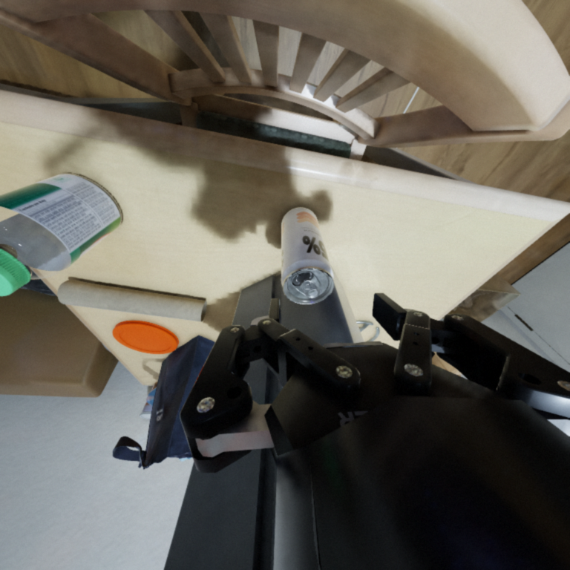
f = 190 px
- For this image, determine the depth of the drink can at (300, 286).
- 8.2 inches
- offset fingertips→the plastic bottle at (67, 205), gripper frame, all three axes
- Left by 11.0 inches, up by 3.3 inches, forward by 3.1 inches
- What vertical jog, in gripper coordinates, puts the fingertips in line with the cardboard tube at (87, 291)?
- Down by 2.4 inches
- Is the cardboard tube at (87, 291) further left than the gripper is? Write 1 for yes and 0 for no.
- 1
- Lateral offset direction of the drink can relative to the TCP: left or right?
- Left
